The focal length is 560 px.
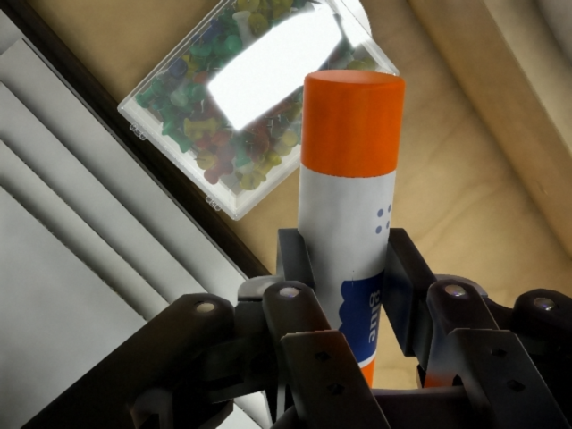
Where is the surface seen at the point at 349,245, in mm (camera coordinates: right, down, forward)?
(17, 8, 155)

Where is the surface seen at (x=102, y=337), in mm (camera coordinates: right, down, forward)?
(-82, 55, 253)

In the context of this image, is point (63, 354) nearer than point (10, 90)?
No

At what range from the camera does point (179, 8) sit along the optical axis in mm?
233

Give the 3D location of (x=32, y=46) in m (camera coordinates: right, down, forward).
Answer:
(-0.101, -0.067, 0.225)

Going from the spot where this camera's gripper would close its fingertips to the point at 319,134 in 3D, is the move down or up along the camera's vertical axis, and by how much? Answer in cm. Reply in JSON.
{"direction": "up", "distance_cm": 3.4}

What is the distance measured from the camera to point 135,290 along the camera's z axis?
25.4cm

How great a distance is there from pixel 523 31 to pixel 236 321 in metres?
0.118

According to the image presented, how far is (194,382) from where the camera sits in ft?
0.407

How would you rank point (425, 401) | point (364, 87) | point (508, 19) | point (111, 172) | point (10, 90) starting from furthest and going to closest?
point (111, 172) → point (10, 90) → point (508, 19) → point (364, 87) → point (425, 401)

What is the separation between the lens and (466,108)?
258 mm

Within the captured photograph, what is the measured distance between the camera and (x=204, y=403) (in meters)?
0.125

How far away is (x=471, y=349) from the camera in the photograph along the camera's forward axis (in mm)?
101

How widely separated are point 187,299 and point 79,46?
15.8cm

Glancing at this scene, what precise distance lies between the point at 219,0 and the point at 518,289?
8.14 inches

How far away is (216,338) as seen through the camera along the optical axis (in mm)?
116

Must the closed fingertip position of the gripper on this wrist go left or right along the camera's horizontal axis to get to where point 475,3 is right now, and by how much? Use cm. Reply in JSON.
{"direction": "right", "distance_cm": 4.0}

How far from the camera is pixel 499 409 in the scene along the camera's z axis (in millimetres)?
87

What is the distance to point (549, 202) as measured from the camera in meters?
0.251

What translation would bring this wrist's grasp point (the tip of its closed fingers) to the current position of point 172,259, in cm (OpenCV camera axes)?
(-6.8, 0.8, 8.1)

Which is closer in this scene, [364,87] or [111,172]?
[364,87]

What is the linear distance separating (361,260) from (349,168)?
27 millimetres

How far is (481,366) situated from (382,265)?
0.069 meters

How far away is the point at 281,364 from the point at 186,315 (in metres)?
0.024

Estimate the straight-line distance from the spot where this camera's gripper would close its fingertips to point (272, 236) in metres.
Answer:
0.103

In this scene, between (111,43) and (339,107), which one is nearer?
(339,107)

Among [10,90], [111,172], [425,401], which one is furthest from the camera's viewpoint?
[111,172]
